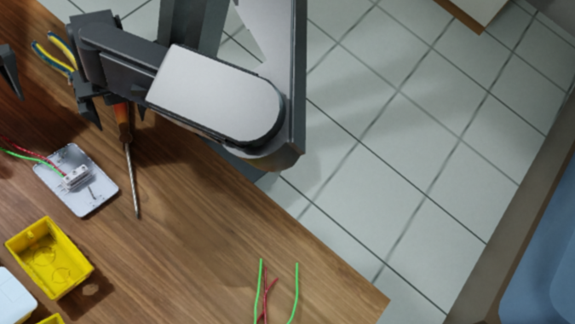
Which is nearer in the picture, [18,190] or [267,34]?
[267,34]

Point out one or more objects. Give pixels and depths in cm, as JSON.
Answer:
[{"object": "screwdriver", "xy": [123, 117], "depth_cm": 94.5}, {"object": "white socket outlet", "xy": [83, 198], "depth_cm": 87.3}, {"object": "empty yellow wall box", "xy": [41, 261], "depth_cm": 80.8}]

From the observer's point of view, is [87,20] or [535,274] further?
[535,274]

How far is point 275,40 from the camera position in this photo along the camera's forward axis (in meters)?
0.61

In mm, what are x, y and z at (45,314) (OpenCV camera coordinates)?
(-358, 225, 776)

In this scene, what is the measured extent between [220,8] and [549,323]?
1.20 metres

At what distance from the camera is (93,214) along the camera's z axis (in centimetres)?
86.8

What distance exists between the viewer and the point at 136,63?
657 mm

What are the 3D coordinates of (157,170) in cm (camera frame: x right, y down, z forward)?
(-23.3, 1.6, 93.7)

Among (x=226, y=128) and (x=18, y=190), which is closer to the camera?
(x=226, y=128)

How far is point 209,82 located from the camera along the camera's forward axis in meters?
0.60

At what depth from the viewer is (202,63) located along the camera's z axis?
60.8 centimetres

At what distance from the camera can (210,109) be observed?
59.3cm

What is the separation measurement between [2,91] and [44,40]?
0.448 ft

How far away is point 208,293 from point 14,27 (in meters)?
0.62

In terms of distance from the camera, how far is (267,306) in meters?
0.87

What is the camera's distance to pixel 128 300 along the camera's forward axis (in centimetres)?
81.7

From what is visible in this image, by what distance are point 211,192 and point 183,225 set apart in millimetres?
82
